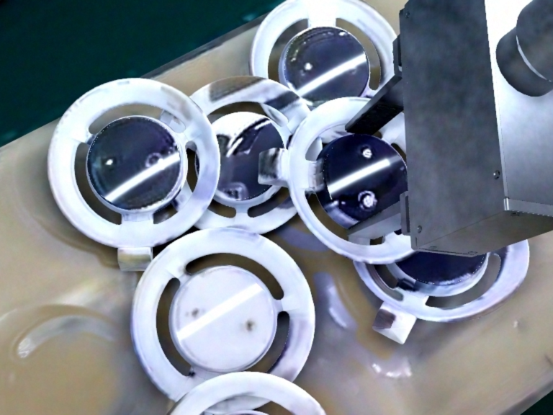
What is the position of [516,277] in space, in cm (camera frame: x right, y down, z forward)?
(17.9, 5.2, 47.2)

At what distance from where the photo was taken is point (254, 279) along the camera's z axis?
0.471 meters

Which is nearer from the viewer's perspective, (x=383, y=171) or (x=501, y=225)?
(x=501, y=225)

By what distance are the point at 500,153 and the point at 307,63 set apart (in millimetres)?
272

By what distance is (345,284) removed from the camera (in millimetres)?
505

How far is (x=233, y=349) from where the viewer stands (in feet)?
1.498

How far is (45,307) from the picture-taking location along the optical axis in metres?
0.485

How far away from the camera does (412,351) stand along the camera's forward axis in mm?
487

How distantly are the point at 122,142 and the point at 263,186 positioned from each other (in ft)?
0.387

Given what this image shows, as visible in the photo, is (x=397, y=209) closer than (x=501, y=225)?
No

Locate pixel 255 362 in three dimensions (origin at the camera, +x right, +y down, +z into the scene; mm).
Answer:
(-15, 115, 466)

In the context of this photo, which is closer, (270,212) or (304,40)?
(270,212)

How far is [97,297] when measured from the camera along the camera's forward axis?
1.607ft

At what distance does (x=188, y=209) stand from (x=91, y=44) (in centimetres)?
21.2

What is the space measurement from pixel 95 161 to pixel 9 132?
0.119 metres

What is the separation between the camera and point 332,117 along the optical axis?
1.638 ft

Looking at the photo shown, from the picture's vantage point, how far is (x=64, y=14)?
1.980 ft
